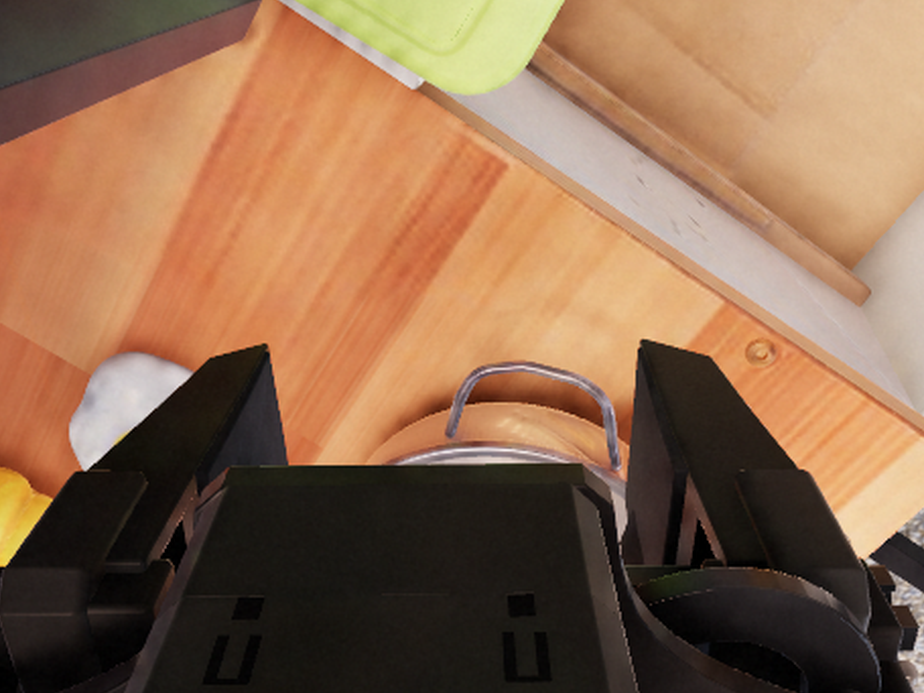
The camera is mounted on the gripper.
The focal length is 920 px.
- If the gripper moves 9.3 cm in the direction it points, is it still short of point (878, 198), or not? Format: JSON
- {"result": true}
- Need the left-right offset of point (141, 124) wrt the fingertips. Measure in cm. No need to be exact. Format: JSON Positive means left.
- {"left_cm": 8}
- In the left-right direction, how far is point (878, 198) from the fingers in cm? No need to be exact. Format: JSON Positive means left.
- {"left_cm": -13}
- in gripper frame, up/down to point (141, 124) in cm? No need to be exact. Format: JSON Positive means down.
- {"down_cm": -2}
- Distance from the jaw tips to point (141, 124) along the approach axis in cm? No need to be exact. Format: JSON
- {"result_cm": 10}
